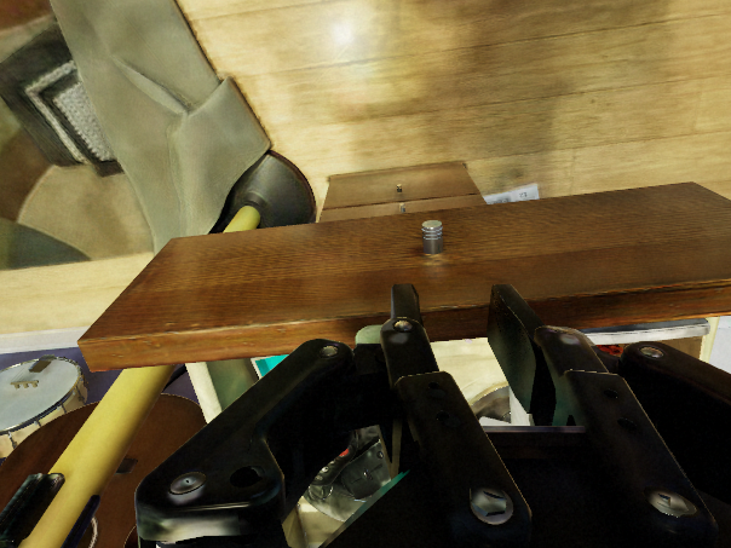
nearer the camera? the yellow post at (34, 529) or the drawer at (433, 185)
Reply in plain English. The yellow post.
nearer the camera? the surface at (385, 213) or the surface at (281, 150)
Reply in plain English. The surface at (385, 213).
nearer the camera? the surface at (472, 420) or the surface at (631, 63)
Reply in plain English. The surface at (472, 420).
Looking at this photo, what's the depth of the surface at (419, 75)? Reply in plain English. 117.8 centimeters or so.
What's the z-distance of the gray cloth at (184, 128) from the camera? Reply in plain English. I'd estimate 111.4 centimeters.
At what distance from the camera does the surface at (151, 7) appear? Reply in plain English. Estimated at 106.9 centimeters.
